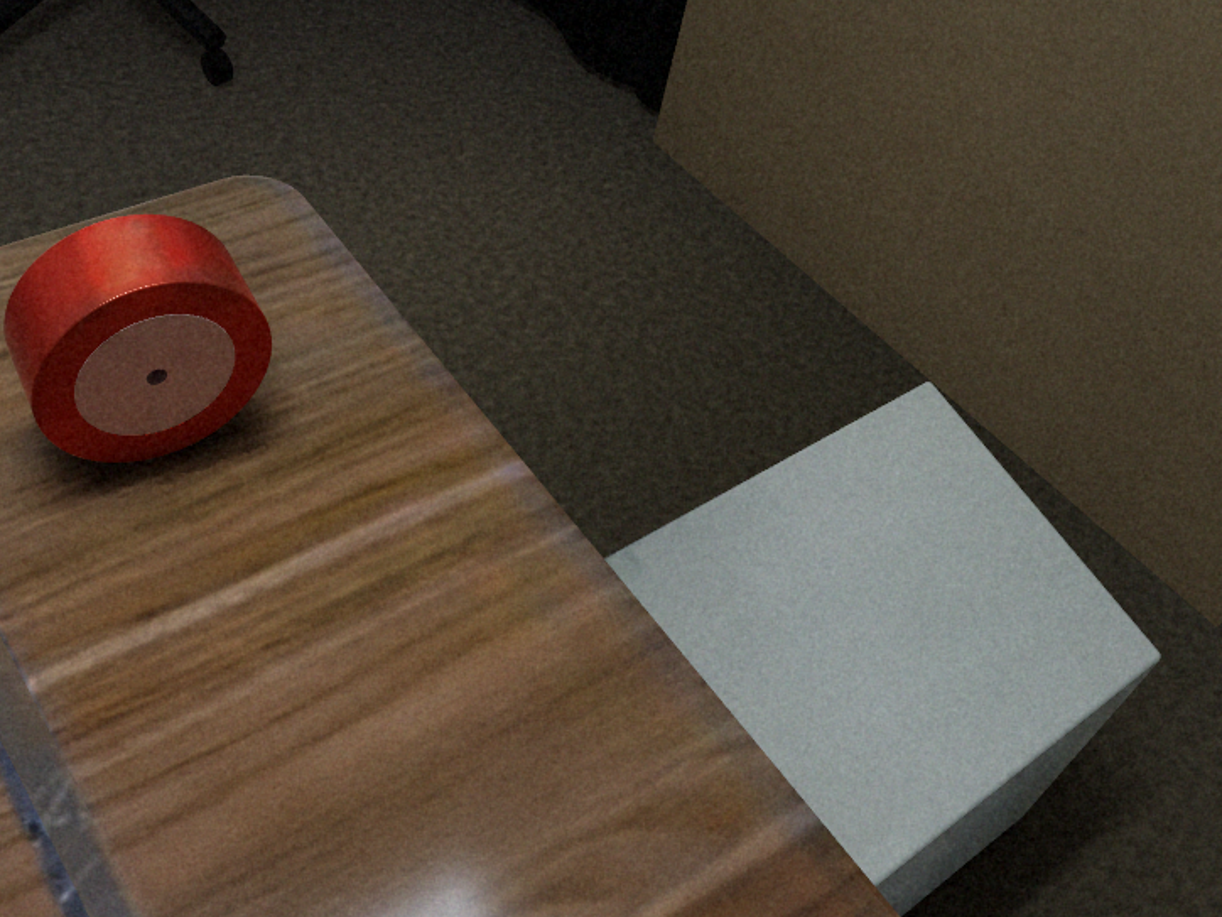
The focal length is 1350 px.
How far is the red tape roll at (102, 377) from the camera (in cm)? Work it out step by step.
Physical span ≈ 8.8 cm
Edge pixels: (25, 392), (246, 282)
Span in the image = √((246 − 25)² + (392 − 282)²) = 247 px
Depth = focal length × physical span / span in the image = 1350 × 8.8 / 247 = 48.1 cm
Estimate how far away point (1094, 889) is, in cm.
138.5
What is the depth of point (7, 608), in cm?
48.1
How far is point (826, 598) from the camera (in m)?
1.209
